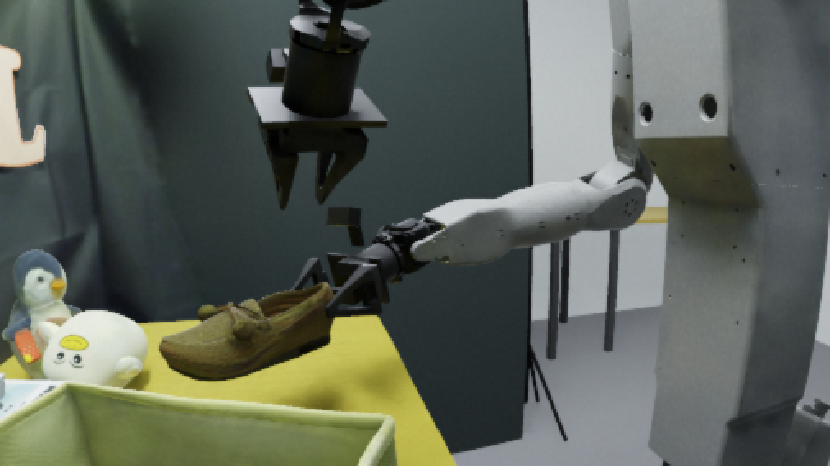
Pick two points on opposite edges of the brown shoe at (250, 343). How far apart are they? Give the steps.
Actual size ≈ 8.2 cm
Edges: (242, 303), (256, 372)
Apparent size = √((256 − 242)² + (372 − 303)²) = 70 px
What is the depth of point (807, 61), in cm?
48.4
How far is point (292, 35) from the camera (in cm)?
34.7
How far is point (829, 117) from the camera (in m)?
0.508
